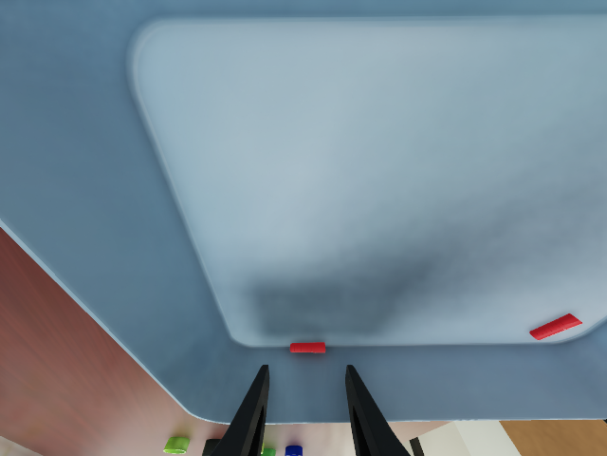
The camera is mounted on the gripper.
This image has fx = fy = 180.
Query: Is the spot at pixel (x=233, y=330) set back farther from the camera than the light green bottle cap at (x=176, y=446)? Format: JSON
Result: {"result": false}
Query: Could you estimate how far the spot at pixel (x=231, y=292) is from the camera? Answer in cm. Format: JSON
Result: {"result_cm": 10.4}
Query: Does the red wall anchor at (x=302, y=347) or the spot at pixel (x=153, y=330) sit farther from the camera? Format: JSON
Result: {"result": "red wall anchor at (x=302, y=347)"}
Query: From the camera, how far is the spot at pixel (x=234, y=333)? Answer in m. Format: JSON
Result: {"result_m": 0.126}
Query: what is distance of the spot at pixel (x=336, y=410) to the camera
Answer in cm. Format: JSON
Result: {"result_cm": 11.0}
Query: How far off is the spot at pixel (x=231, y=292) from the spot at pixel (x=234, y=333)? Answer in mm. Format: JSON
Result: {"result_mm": 44}
